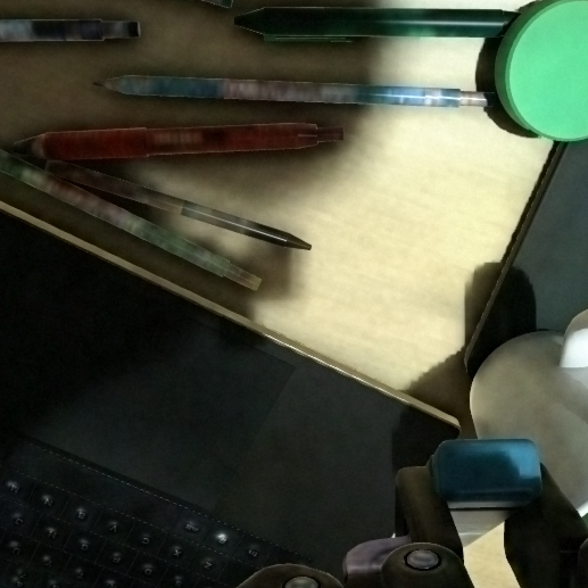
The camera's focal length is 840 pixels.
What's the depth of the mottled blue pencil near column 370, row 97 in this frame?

about 391 millimetres

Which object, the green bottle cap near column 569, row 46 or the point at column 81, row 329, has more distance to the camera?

the point at column 81, row 329

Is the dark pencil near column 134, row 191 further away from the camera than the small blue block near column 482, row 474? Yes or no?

yes

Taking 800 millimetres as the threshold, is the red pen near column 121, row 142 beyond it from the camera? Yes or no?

no

